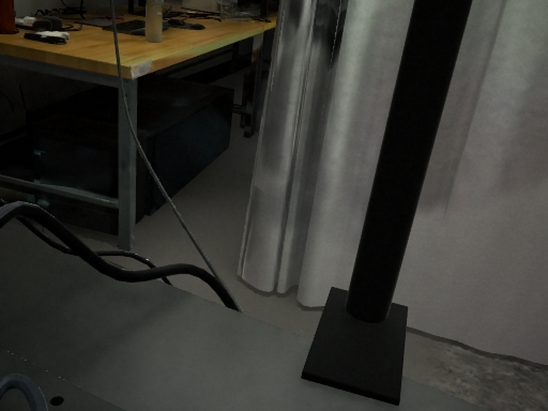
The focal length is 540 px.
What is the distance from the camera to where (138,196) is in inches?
97.29

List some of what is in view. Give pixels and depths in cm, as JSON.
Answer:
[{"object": "bottle", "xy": [150, 34], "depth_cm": 246.0}]

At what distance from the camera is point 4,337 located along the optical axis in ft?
1.102

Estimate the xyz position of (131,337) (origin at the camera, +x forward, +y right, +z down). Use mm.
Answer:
(350, -92, 85)

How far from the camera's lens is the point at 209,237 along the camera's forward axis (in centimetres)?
252.3

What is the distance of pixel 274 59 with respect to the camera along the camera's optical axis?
1.841 metres

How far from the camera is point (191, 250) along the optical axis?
7.824 feet

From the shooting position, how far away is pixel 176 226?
2.574m

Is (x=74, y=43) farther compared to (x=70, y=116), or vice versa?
(x=70, y=116)

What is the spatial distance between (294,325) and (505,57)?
1.139m

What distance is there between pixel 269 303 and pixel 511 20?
4.165 ft

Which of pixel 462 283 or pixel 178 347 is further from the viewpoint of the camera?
pixel 462 283

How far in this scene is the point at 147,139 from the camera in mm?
2457

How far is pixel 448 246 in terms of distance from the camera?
1884mm

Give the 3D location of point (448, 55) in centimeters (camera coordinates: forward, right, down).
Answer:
(31.2, 10.0, -8.6)

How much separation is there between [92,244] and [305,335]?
100.7cm

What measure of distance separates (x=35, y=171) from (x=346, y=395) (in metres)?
2.329

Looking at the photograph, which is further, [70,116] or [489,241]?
[70,116]
